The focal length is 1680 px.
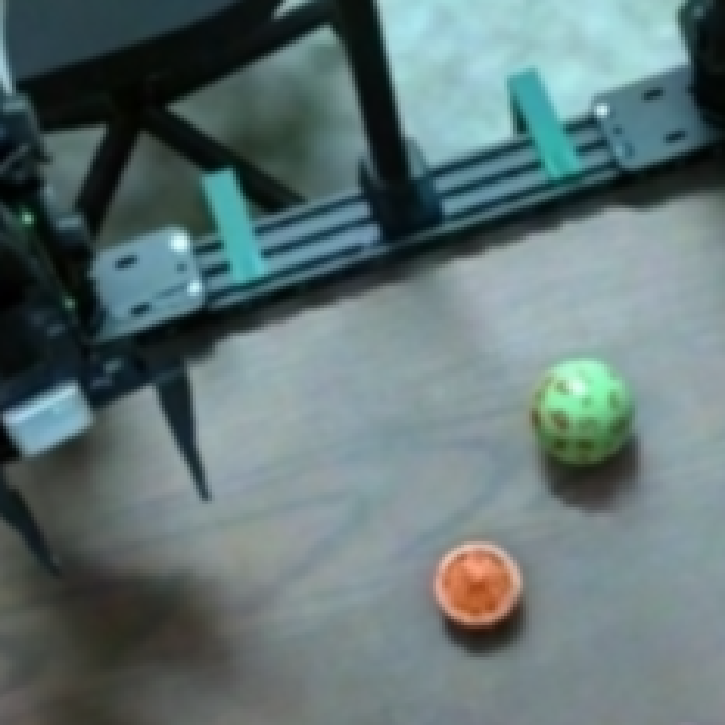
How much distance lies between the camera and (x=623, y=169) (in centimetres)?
115.7

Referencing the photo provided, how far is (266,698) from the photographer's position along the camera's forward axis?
1047mm

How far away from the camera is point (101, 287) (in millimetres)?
1164

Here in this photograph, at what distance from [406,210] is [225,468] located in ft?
0.703

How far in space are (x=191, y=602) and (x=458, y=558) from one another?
6.90 inches

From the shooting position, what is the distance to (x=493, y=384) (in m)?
1.127

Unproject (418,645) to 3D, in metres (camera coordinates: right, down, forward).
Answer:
(0.035, 0.176, 1.049)

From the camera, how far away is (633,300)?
1142 millimetres

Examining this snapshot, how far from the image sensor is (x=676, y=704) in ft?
3.309

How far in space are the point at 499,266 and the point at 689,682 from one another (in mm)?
321

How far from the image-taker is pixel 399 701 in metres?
1.034

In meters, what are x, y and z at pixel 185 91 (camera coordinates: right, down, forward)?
(-0.217, -0.332, 2.079)

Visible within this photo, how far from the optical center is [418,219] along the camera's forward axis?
116.0 cm
